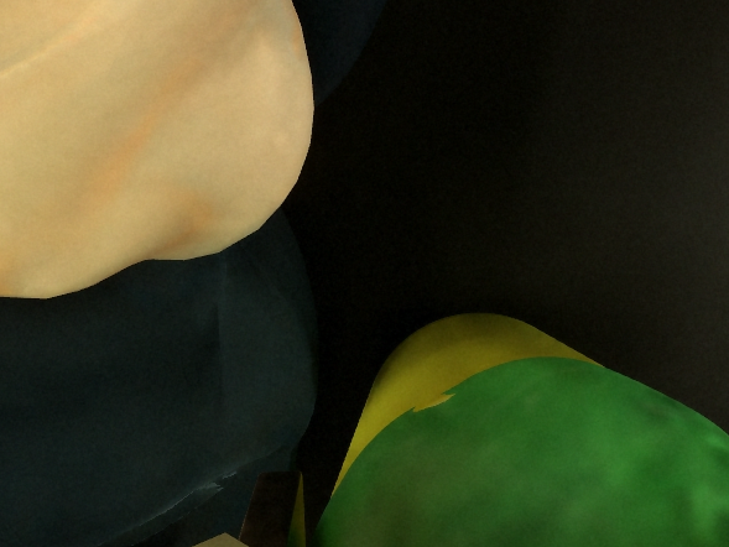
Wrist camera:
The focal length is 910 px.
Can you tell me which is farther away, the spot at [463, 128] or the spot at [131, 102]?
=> Of the pair the spot at [463, 128] and the spot at [131, 102], the one farther out is the spot at [463, 128].
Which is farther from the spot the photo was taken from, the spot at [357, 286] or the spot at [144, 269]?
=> Comparing how far the spot at [357, 286] and the spot at [144, 269] are from the camera, the farther is the spot at [357, 286].
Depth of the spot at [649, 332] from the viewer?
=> The z-distance from the camera to the spot at [649, 332] is 9.0 inches.
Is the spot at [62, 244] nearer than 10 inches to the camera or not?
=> Yes.
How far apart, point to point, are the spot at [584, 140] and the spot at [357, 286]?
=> The direct distance between the spot at [584, 140] and the spot at [357, 286] works out to 2.6 inches.
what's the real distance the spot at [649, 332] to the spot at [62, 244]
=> The direct distance between the spot at [649, 332] and the spot at [62, 244] works out to 5.9 inches.
